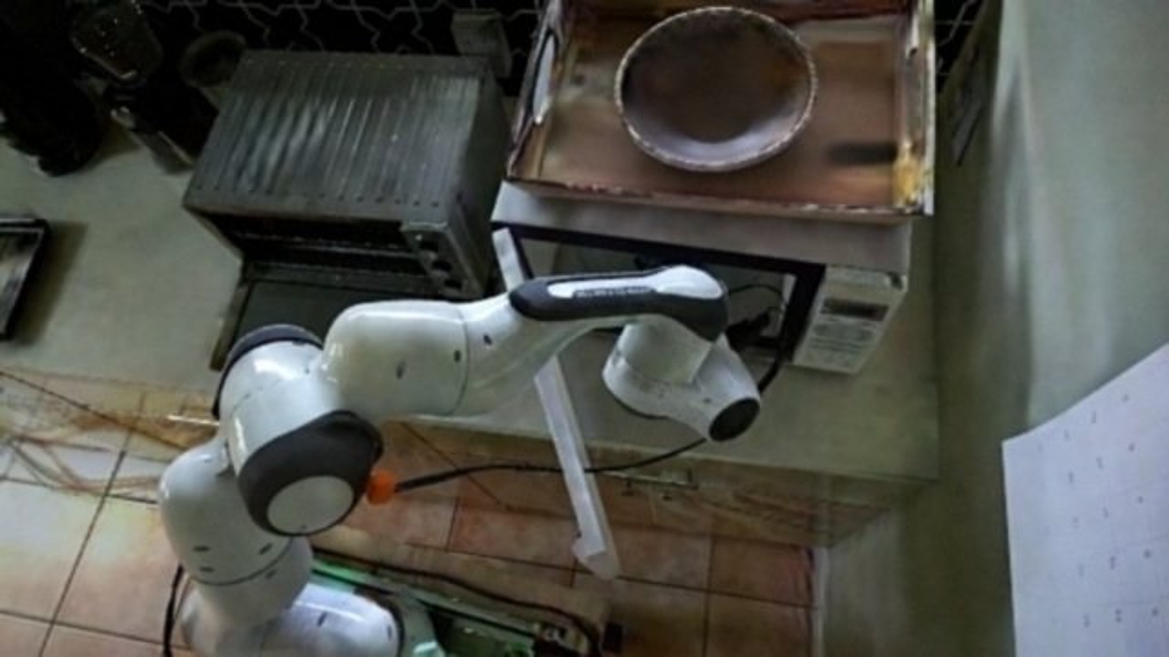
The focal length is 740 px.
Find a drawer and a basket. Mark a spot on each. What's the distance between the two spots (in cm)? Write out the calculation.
Drawer: at (662, 471), depth ≈ 129.6 cm
Basket: at (691, 117), depth ≈ 97.3 cm
Gap across the image ≈ 52.6 cm
Depth gap = 129.6 - 97.3 = 32.3 cm
Distance = sqrt(gap across the image^2 + depth gap^2) = sqrt(52.6^2 + 32.3^2) = 61.7 cm
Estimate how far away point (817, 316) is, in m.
0.95
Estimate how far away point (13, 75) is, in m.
1.33
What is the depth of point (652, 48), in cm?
98.2
